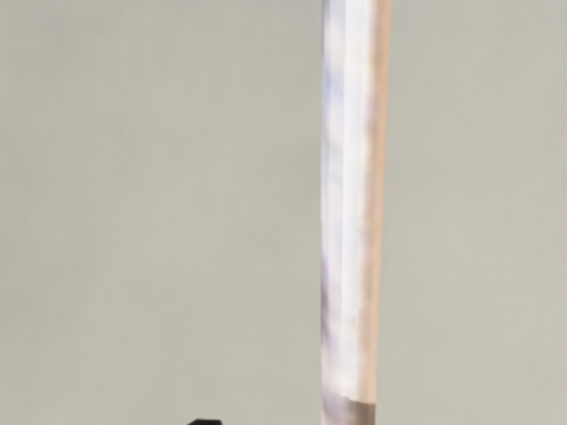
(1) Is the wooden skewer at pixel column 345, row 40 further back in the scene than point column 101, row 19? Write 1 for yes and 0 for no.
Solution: 0
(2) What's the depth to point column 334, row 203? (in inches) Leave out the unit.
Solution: 3.7
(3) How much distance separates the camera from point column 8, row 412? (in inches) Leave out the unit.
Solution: 25.0
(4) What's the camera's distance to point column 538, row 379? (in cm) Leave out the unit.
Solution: 61.2
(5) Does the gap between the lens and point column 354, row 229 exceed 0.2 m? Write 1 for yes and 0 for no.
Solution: 0
